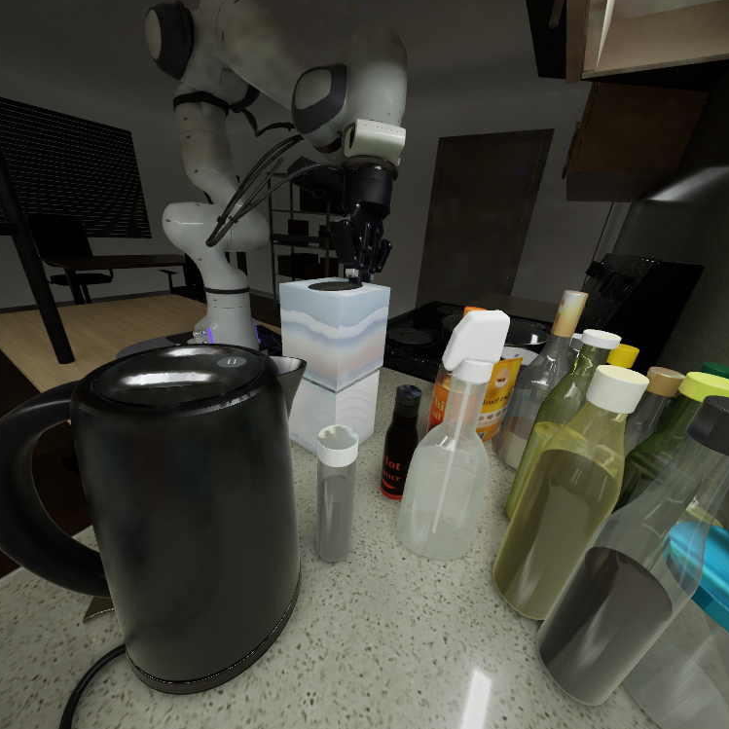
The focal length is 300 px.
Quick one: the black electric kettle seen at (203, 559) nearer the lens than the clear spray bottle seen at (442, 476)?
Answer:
Yep
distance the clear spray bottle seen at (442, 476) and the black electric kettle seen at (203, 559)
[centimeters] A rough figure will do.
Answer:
21
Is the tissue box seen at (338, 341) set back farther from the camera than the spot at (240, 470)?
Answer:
Yep
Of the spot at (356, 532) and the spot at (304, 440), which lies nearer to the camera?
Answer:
spot at (356, 532)
